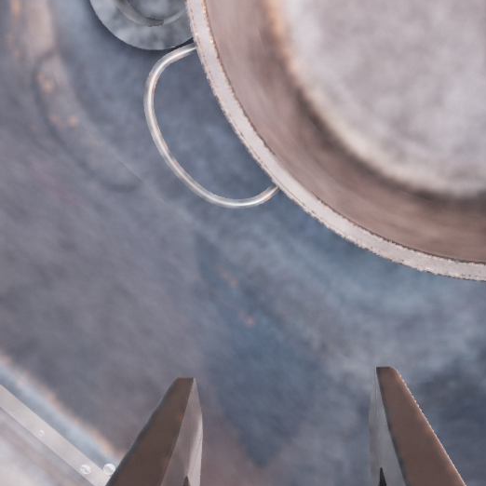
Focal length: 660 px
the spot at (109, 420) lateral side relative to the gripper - Left.
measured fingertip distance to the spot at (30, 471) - 169 mm.
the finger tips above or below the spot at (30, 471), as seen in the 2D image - Above.
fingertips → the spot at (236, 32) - 273 mm.
